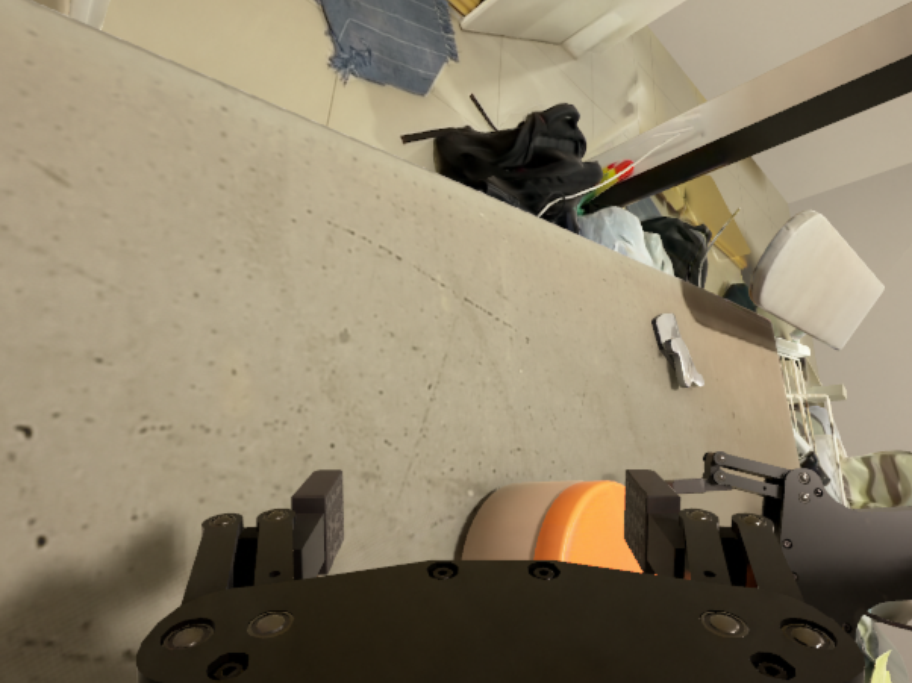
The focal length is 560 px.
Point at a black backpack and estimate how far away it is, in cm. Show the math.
Pixel: (538, 140)
Edges: (401, 135), (585, 153)
Apparent size = √((585 - 401)² + (153 - 135)²) = 185 px
True size ≈ 52.6 cm
Distance from the camera = focal length · true size / apparent size = 560 · 52.6 / 185 = 159.2 cm
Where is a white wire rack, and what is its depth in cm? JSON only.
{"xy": [791, 347], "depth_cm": 74.8}
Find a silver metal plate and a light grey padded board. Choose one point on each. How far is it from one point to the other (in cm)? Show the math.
Silver metal plate: pixel (665, 333), depth ≈ 47.0 cm
Light grey padded board: pixel (790, 282), depth ≈ 50.0 cm
Offset across the image ≈ 12.9 cm
Depth offset = 50.0 - 47.0 = 3.0 cm
Distance = √(offset across the image² + depth offset²) = √(12.9² + 3.0²) = 13.2 cm
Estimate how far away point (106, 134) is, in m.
0.198
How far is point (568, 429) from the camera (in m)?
0.351
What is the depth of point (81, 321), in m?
0.179
